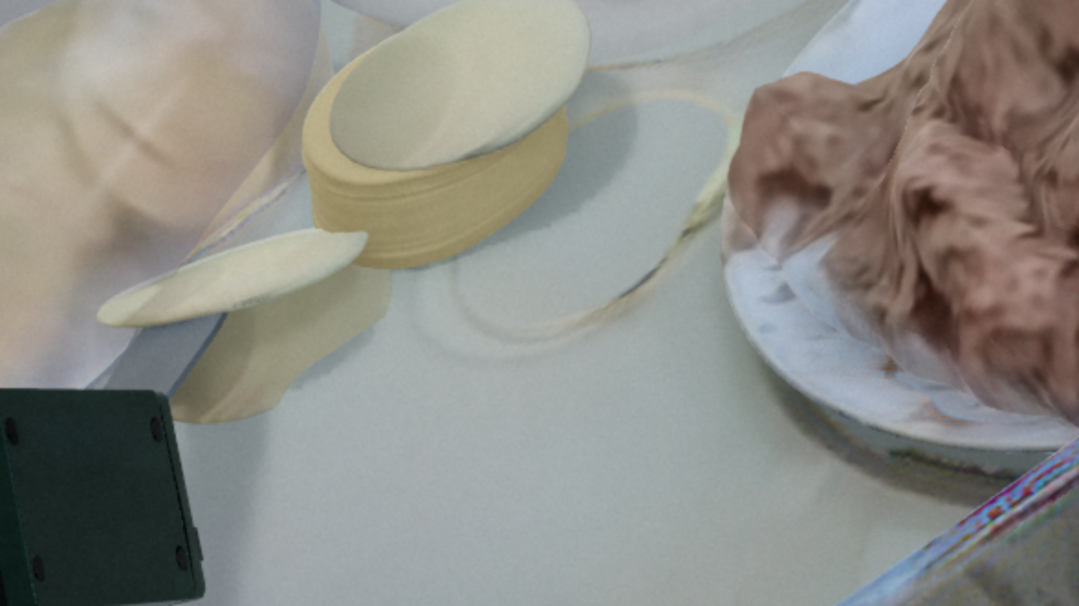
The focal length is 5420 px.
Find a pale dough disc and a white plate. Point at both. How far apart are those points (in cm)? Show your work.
Pale dough disc: at (248, 288), depth ~ 135.2 cm
White plate: at (869, 385), depth ~ 125.0 cm
Offset across the image ~ 15.4 cm
Depth offset = 135.2 - 125.0 = 10.2 cm
Straight-line distance = sqrt(offset across the image**2 + depth offset**2) = sqrt(15.4**2 + 10.2**2) = 18.5 cm
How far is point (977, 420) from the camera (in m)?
1.226
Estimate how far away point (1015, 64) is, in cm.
124.8
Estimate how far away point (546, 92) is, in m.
1.364
